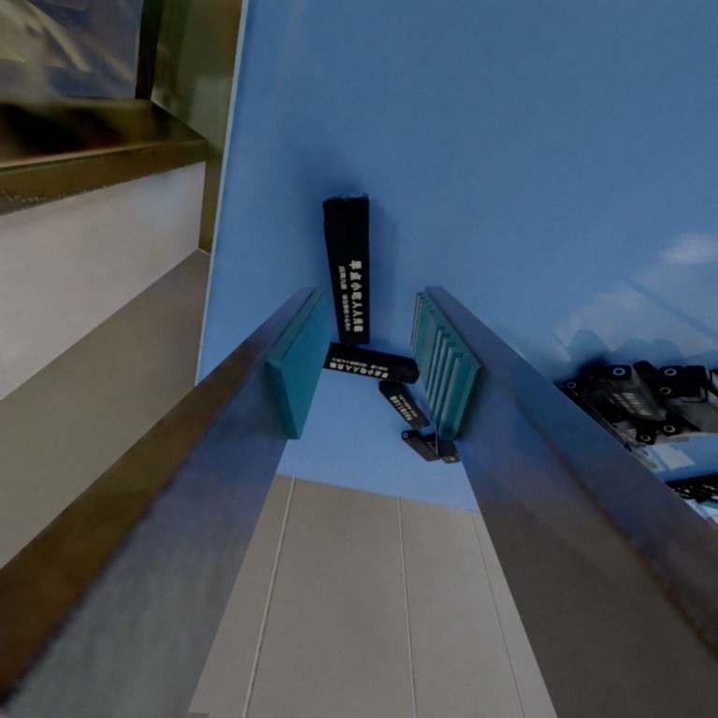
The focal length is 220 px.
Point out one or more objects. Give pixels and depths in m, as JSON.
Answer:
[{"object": "black lighter", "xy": [351, 251], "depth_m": 0.101}]

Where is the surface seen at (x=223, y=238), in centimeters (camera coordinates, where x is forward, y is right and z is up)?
(11.1, -6.7, 5.9)

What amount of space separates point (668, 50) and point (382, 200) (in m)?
0.091

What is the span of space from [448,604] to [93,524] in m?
1.070

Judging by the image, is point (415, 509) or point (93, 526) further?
point (415, 509)

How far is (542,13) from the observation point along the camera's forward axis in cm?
6.4

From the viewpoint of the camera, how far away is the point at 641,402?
15.9 cm

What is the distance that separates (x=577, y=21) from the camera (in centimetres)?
6.5

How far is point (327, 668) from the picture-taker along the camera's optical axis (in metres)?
0.495

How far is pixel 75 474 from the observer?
0.462 meters

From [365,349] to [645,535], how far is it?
14.4cm

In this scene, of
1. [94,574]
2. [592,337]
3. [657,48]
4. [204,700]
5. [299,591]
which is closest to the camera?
[94,574]

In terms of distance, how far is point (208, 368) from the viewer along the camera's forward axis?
0.611ft

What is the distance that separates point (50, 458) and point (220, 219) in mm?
715

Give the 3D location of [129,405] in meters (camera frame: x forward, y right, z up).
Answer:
(0.570, -0.582, -0.117)

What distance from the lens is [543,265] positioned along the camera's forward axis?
11.6 centimetres

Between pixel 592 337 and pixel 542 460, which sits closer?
pixel 542 460

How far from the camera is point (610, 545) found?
0.058 ft
